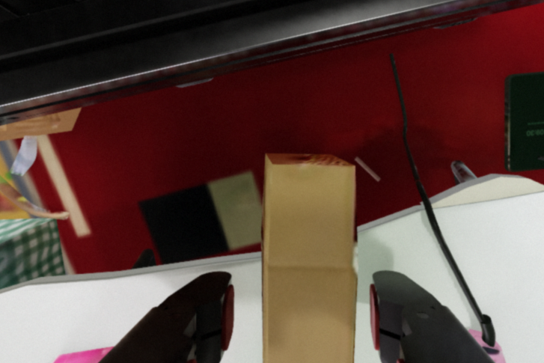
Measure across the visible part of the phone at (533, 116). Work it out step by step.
Actual span: about 14.4 cm
Edge pixels: (533, 72), (533, 169)
Apparent span = 169 - 72 = 97 px
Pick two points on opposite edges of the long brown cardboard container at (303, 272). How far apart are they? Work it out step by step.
Actual span: about 6.8 cm
Edge pixels: (262, 272), (357, 272)
Apparent span = 357 - 262 = 95 px
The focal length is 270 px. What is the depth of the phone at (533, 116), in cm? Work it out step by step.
Distance from the camera = focal length * actual span / apparent span = 270 * 14.4 / 97 = 40.1 cm
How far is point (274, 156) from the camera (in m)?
0.194
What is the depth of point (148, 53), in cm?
13.7
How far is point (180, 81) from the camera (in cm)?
17.6
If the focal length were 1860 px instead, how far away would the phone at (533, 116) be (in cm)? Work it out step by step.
Distance from the camera = focal length * actual span / apparent span = 1860 * 14.4 / 97 = 276.1 cm
